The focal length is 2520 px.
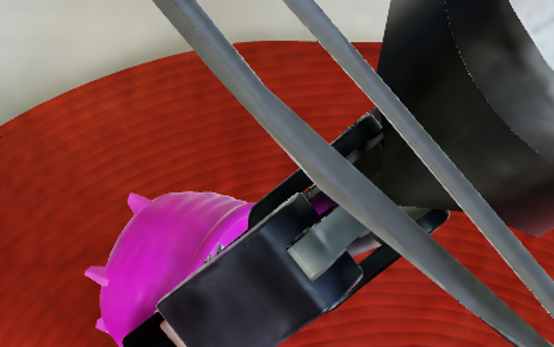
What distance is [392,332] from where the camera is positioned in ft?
2.536

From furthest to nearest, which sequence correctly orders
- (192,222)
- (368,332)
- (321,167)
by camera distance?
1. (368,332)
2. (192,222)
3. (321,167)

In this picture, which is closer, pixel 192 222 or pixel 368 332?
pixel 192 222

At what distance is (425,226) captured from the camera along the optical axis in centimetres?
65.7

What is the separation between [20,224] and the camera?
2.602 feet

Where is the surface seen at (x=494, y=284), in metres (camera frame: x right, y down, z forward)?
(0.068, 0.035, 0.787)

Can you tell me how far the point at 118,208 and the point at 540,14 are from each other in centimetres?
24.8

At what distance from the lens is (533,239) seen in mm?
800

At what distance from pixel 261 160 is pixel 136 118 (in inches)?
1.74

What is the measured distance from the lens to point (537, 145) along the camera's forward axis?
606mm

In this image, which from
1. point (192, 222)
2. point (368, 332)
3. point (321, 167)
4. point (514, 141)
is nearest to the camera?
point (321, 167)

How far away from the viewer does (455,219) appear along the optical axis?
803mm

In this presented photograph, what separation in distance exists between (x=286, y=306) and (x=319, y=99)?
219 mm

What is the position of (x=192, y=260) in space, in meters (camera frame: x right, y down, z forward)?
(-0.023, 0.024, 0.702)

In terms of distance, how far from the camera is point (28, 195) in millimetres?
801

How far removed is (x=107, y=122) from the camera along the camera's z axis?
823 mm

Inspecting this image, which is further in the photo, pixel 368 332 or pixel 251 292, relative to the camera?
pixel 368 332

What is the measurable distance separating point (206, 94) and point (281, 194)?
0.573 ft

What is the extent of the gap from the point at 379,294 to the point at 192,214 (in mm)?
92

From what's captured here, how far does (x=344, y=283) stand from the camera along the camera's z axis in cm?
62.0

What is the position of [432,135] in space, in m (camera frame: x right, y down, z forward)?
(0.038, -0.009, 0.619)

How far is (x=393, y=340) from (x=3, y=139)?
5.75 inches

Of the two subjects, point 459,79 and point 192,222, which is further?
point 192,222
